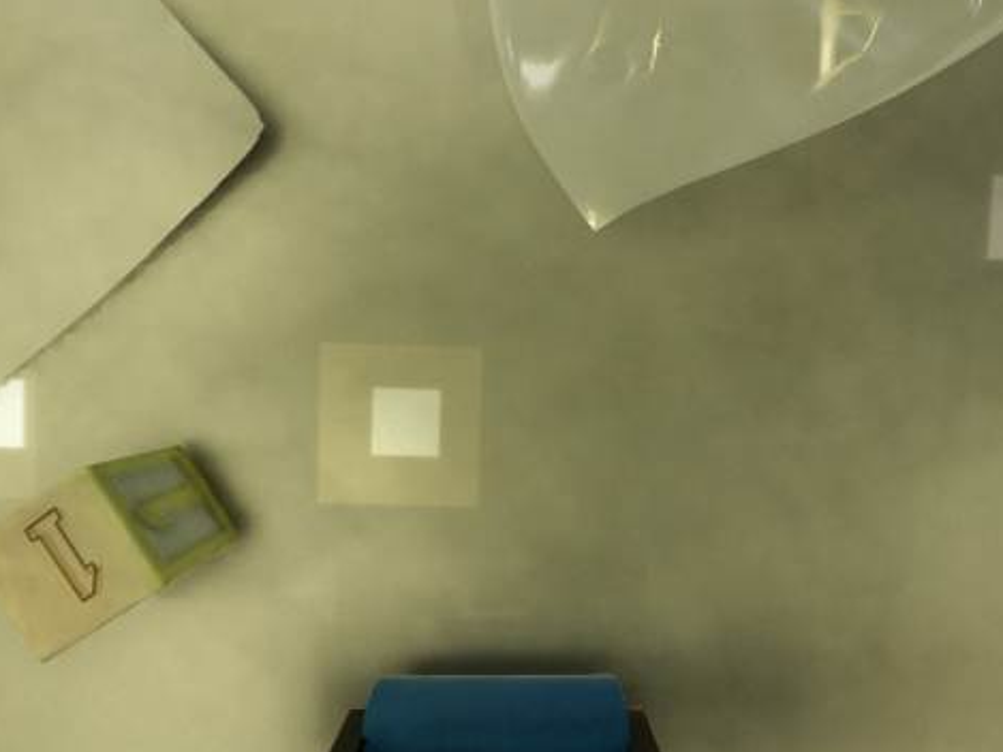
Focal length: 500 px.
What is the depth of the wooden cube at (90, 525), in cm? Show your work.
True span ≈ 2.9 cm
Opposite edges: (62, 481), (140, 602)
Apparent span = √((140 - 62)² + (602 - 481)²) = 144 px
Depth = focal length × true span / apparent span = 500 × 2.9 / 144 = 10.1 cm
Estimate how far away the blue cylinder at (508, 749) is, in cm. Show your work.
True span ≈ 5.6 cm
Opposite edges: (365, 749), (626, 749)
Apparent span = 626 - 365 = 261 px
Depth = focal length × true span / apparent span = 500 × 5.6 / 261 = 10.7 cm
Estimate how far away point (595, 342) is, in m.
0.131
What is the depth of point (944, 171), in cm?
13.1
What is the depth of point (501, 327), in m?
0.131
